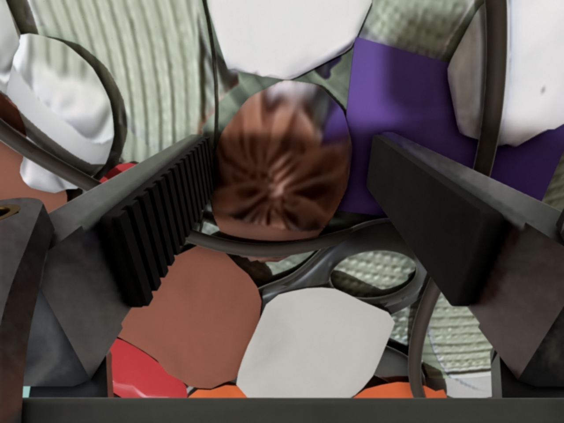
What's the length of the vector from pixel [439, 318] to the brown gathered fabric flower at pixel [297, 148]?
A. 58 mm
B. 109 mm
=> B.
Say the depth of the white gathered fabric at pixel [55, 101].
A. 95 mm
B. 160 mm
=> A.
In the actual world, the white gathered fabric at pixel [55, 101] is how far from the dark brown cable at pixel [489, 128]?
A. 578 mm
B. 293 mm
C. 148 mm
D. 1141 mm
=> C.
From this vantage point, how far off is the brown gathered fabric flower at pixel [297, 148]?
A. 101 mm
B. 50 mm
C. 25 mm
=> A.
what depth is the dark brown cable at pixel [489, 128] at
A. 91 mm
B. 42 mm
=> A.
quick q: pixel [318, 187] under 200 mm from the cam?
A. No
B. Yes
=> B.
